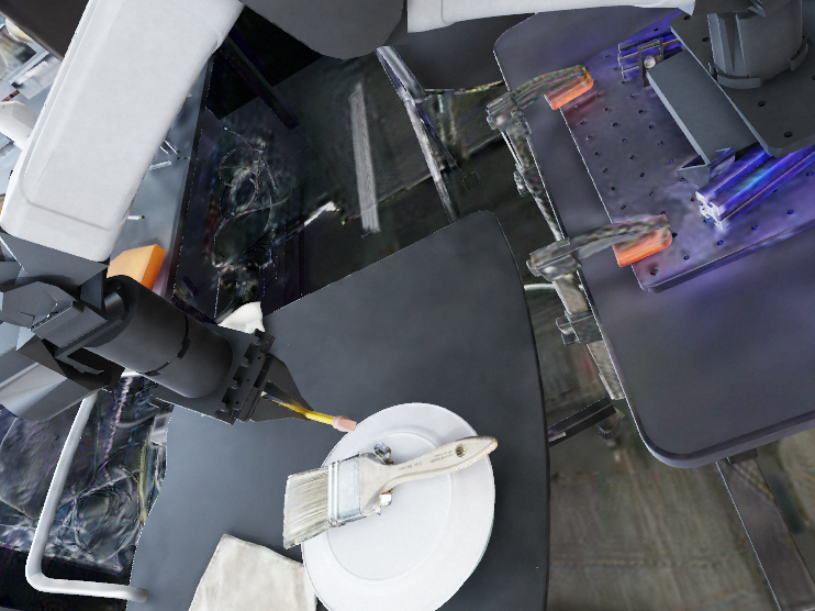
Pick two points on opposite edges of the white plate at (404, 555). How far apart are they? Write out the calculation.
Actual size ≈ 17.0 cm
Opposite edges: (323, 604), (494, 499)
Size in pixels = √((494 − 323)² + (604 − 499)²) = 201 px
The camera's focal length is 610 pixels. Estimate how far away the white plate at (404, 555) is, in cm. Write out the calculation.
Distance = focal length × actual size / size in pixels = 610 × 17.0 / 201 = 51.6 cm
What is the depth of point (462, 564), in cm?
46.7
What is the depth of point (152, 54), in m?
0.31
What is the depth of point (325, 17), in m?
0.30
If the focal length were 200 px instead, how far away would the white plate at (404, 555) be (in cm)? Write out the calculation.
Distance = focal length × actual size / size in pixels = 200 × 17.0 / 201 = 16.9 cm
